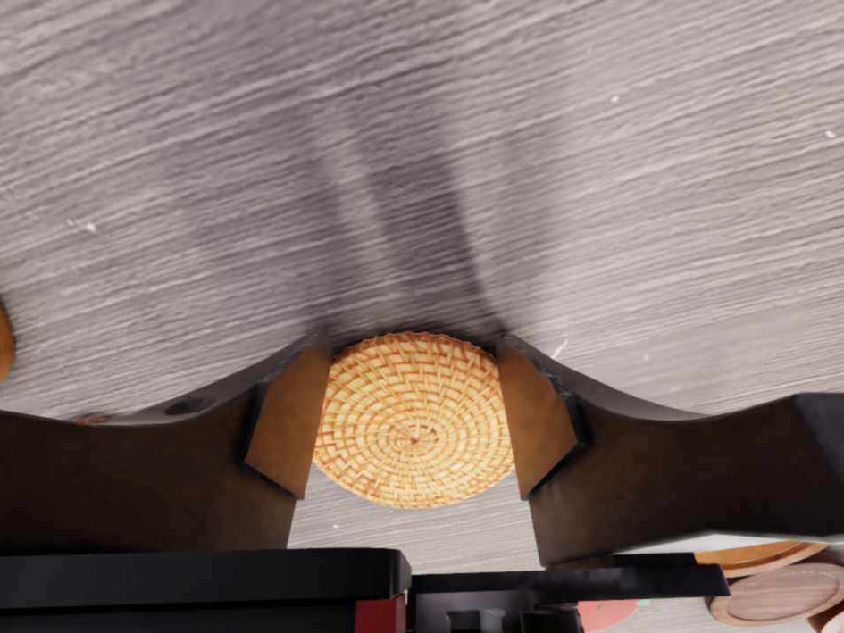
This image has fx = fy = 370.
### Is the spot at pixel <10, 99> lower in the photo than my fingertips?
No

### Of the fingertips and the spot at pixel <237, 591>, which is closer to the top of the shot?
The fingertips

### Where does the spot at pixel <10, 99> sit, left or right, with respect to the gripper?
left

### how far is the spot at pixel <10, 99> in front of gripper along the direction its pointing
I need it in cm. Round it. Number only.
4

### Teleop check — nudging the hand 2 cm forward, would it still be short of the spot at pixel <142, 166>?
Yes

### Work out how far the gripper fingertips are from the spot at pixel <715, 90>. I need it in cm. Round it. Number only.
12

